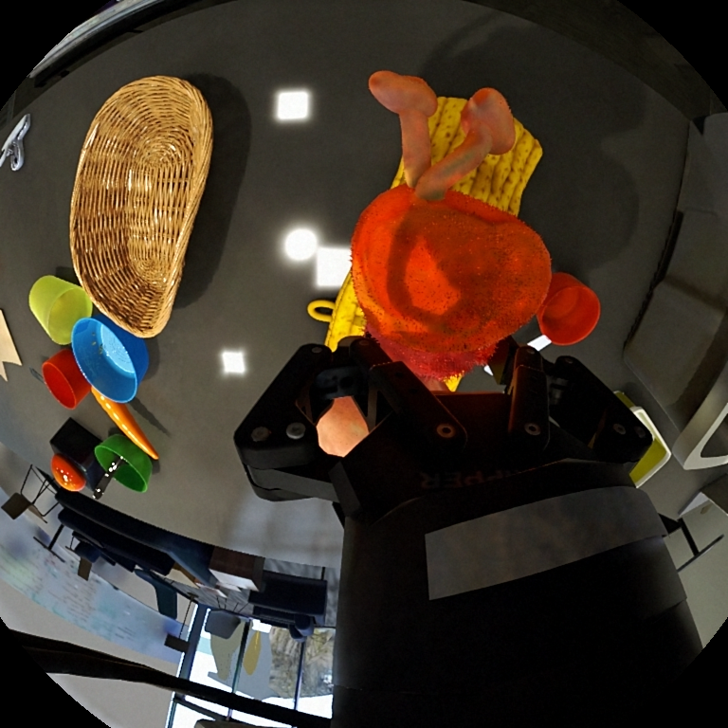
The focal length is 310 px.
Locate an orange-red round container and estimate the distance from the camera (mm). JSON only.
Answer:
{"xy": [72, 388], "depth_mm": 301}

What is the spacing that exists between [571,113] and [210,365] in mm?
456

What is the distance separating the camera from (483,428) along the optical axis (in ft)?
0.28

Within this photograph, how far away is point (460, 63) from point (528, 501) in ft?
0.97

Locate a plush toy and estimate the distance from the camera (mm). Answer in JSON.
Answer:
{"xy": [460, 276], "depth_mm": 96}

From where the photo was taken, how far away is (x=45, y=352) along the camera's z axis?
0.33 metres

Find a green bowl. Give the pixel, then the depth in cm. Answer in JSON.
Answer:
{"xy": [133, 471], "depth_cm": 44.3}

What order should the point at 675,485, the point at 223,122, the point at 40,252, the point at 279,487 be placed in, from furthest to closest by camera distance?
the point at 675,485 → the point at 40,252 → the point at 223,122 → the point at 279,487

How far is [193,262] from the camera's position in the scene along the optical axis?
258 mm

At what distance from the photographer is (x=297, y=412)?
0.09 m

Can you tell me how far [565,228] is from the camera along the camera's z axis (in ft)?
0.73

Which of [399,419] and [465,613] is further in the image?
[399,419]

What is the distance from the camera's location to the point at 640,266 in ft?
0.75

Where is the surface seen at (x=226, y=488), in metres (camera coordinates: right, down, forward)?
(-0.235, 0.212, 0.454)

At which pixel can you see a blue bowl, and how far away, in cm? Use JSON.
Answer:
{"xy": [118, 367], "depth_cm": 32.9}

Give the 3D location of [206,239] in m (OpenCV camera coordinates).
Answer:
(-0.149, -0.118, 0.246)

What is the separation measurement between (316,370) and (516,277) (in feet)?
0.27

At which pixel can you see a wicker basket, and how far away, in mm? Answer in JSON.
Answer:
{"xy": [160, 273], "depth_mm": 255}

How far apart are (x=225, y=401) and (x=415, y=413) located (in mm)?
328

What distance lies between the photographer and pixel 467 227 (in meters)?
0.10

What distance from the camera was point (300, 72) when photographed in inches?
6.52

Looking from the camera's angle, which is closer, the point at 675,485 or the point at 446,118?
the point at 446,118
